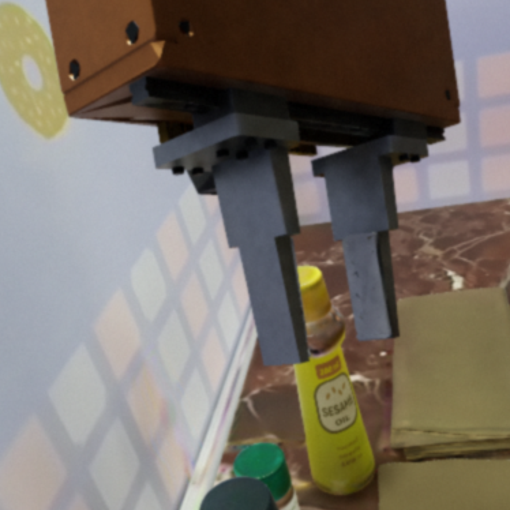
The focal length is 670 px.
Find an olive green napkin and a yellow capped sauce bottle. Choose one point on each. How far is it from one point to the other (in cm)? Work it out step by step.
Olive green napkin: at (434, 450), depth ≈ 55.9 cm
Yellow capped sauce bottle: at (340, 460), depth ≈ 52.6 cm
Gap in the image plane ≈ 8.1 cm
Depth gap = 55.9 - 52.6 = 3.3 cm
Distance = √(gap in the image plane² + depth gap²) = √(8.1² + 3.3²) = 8.7 cm
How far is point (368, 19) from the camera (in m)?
0.227
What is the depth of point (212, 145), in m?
0.187
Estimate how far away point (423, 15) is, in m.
0.256
